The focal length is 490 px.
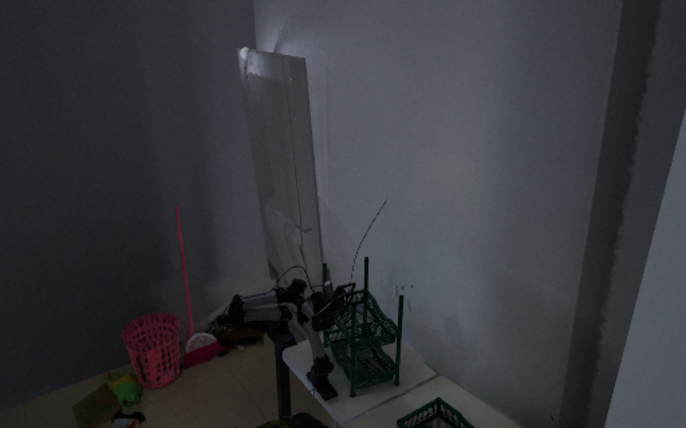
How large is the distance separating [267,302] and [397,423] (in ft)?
2.91

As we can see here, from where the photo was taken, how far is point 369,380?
87.81 inches

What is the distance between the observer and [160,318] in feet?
11.05

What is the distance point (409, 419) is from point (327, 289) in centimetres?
62.7

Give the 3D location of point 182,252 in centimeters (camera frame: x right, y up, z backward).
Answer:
(-108.1, -25.8, -333.1)

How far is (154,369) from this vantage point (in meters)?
3.15

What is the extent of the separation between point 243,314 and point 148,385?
1.24m

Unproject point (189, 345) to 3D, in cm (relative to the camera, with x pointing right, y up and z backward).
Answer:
(-106.2, -91.4, -341.7)

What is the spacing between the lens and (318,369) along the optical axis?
85.65 inches

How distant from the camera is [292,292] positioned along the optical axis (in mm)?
2550

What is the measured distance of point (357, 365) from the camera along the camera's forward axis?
2.40 meters

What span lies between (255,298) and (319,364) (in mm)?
505

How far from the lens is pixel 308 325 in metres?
2.31

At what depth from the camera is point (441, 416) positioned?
2.10m

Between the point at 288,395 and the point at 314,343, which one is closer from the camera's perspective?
the point at 314,343

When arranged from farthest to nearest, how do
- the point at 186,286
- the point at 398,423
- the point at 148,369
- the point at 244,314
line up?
the point at 186,286, the point at 148,369, the point at 244,314, the point at 398,423

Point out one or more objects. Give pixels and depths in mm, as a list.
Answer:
- pink laundry basket (154, 353): 3102 mm
- pink broom (196, 351): 3447 mm
- green plastic rack (390, 339): 2254 mm
- green basket (438, 401): 2104 mm

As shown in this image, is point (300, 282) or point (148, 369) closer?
point (300, 282)
